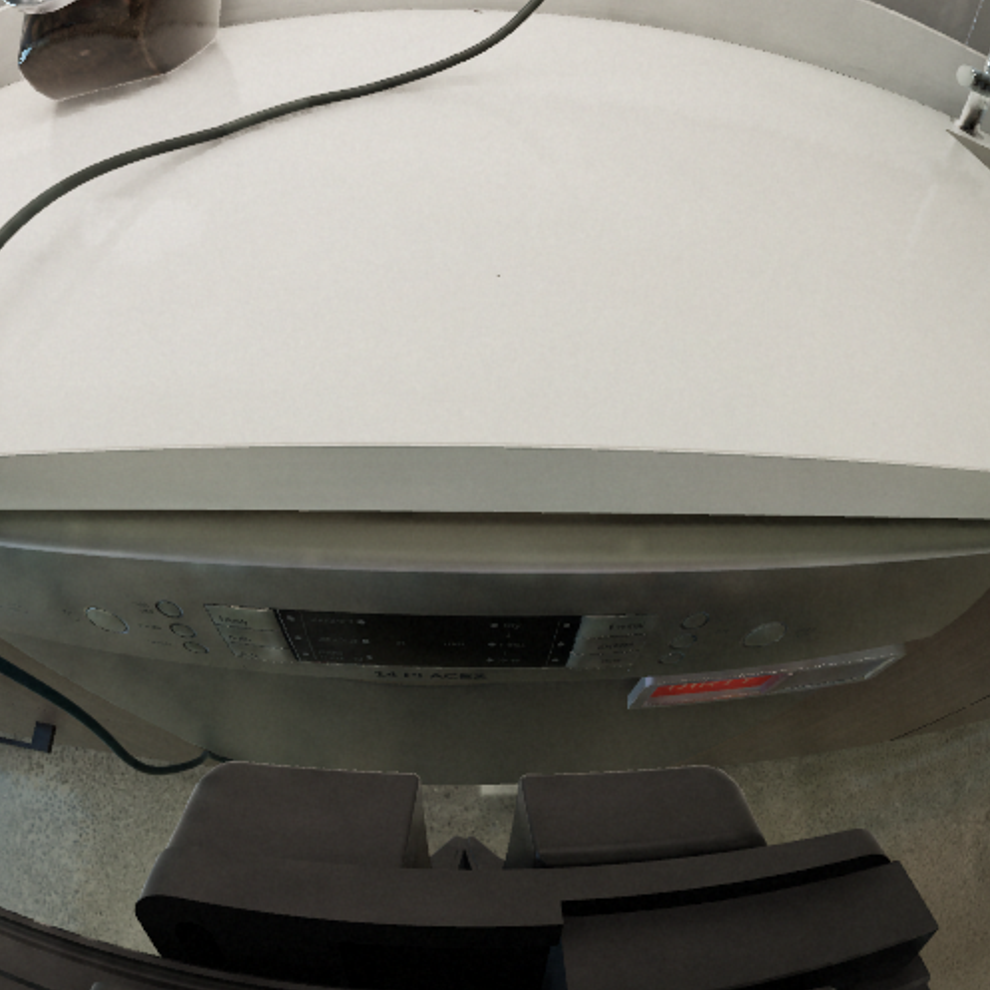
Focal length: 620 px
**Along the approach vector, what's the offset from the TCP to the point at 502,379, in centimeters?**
8.7 cm

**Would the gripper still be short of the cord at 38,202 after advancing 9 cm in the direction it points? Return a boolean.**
True

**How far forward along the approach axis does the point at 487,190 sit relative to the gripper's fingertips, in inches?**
7.3 in

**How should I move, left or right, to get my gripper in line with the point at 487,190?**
Right

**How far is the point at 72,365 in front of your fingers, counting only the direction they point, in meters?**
0.096 m

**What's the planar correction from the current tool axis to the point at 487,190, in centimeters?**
1.0 cm to the right and 18.4 cm up

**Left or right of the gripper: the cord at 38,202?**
Left

